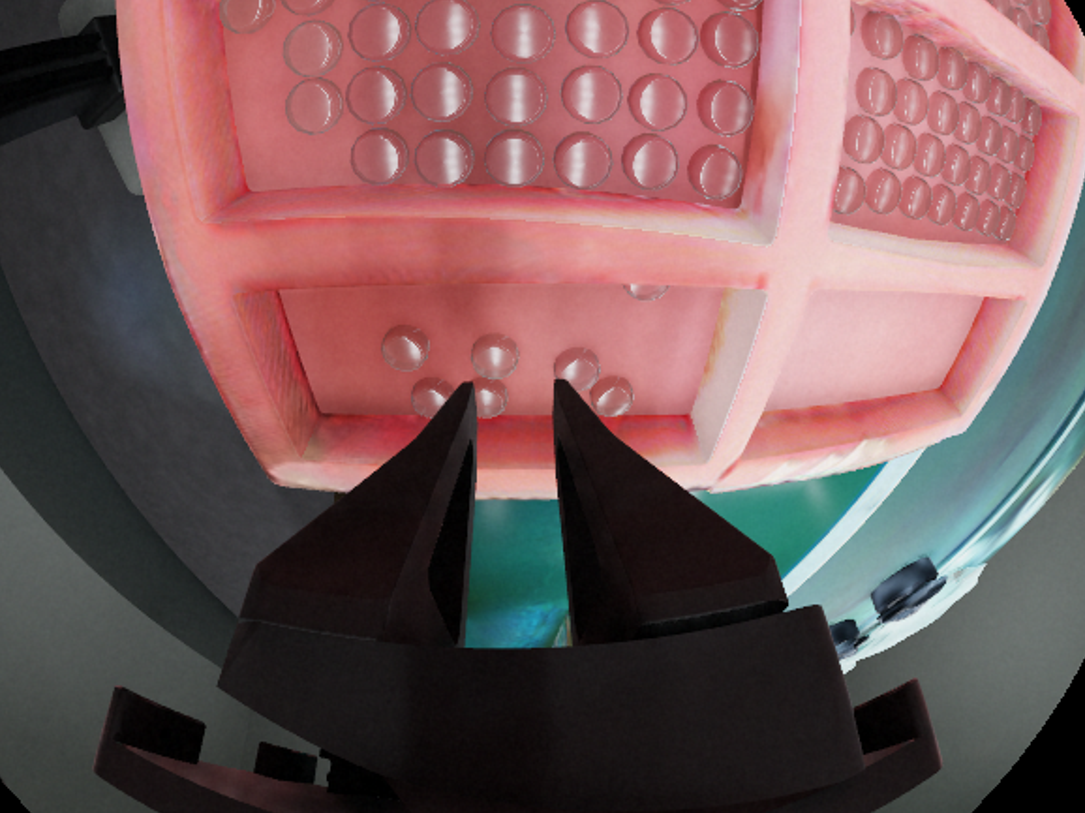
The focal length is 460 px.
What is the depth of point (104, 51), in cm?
39.5
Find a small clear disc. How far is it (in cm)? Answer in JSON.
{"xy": [404, 357], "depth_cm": 13.2}
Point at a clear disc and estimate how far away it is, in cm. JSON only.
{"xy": [498, 357], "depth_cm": 13.2}
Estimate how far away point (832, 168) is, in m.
0.078
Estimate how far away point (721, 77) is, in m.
0.089
